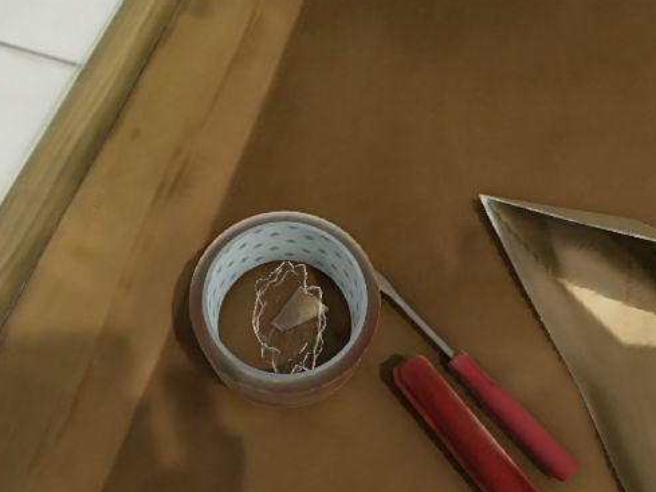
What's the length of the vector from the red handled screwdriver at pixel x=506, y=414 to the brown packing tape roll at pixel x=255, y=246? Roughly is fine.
Straight-line distance, the red handled screwdriver at pixel x=506, y=414 to the brown packing tape roll at pixel x=255, y=246: 17 centimeters.
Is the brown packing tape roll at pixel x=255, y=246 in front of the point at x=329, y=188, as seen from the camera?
Yes.
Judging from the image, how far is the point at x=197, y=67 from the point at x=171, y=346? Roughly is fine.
Between the point at x=197, y=67 and the point at x=171, y=346, the distance is 21 centimeters.
